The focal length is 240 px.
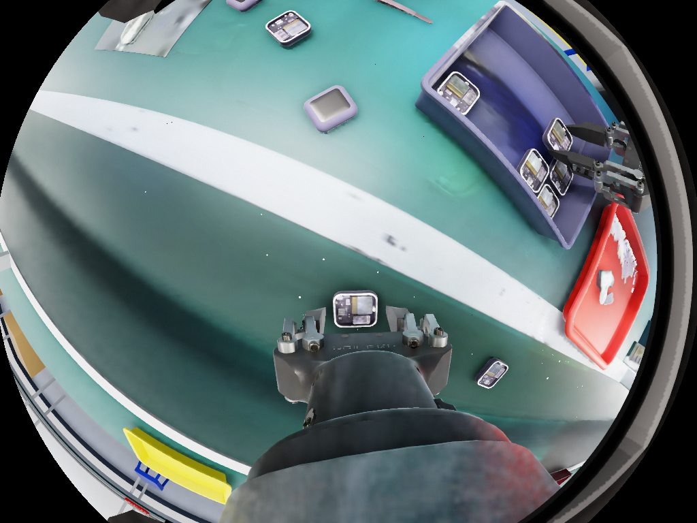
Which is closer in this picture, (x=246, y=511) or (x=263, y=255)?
(x=246, y=511)

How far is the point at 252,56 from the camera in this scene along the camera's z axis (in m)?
0.18

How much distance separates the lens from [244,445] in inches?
12.81

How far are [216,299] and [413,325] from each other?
223 millimetres

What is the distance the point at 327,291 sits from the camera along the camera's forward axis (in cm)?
25.0

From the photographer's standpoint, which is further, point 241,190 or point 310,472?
point 241,190

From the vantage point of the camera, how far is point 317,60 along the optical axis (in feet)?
0.62

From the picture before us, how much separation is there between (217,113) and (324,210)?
16.2 centimetres

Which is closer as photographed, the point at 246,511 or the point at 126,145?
the point at 246,511

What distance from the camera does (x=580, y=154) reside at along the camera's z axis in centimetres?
14.8

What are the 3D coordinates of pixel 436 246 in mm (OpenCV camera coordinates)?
(88, -15, 232)

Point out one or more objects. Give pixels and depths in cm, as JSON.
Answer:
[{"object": "crumpled white tissue", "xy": [602, 280], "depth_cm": 23.7}, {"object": "red tray", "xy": [610, 320], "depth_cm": 27.3}, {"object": "purple watch case", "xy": [337, 100], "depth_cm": 19.0}]

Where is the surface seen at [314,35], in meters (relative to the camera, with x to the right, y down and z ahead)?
(-0.037, -0.243, 0.180)

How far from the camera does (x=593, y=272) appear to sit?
8.41 inches

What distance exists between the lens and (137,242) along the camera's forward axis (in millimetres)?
231

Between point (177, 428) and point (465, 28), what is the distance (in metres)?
0.80

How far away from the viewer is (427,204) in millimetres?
230

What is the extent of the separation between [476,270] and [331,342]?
0.19 m
